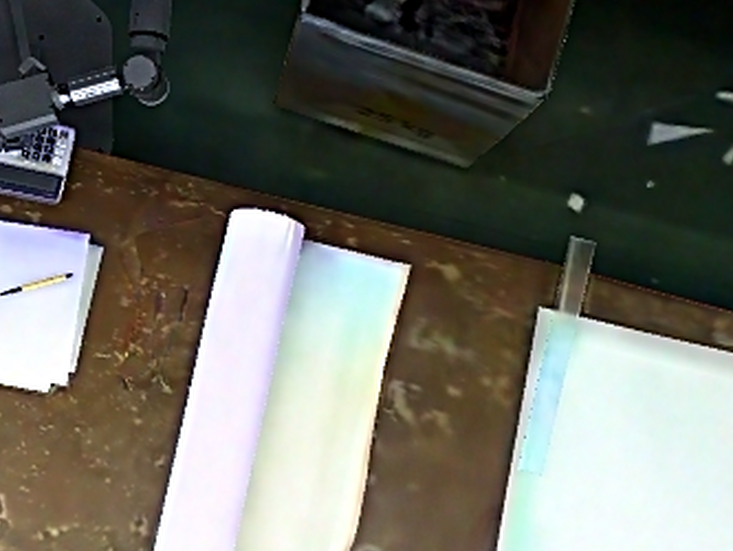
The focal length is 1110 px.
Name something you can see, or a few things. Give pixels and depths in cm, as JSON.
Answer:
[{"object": "short pale ruler", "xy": [575, 245], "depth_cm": 234.1}]

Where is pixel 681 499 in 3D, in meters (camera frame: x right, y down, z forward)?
(0.650, 0.462, 2.296)

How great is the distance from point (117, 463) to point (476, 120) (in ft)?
4.423

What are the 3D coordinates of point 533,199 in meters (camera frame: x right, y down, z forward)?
(0.491, -0.223, 3.287)

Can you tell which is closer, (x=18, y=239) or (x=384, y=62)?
(x=18, y=239)

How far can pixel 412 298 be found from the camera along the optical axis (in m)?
2.245

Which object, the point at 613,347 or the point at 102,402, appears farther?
the point at 613,347

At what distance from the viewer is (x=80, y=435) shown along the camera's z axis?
2050 millimetres

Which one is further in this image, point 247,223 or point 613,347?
point 613,347

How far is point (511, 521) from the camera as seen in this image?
2206 millimetres

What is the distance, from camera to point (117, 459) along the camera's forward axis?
205.8 centimetres

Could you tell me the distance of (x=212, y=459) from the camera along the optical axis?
77.14 inches

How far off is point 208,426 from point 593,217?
170.9cm

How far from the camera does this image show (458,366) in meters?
2.241

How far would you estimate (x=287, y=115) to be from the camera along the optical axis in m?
3.161

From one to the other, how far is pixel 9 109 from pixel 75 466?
660 mm

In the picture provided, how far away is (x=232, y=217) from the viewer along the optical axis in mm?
2100

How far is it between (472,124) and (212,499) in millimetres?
1370
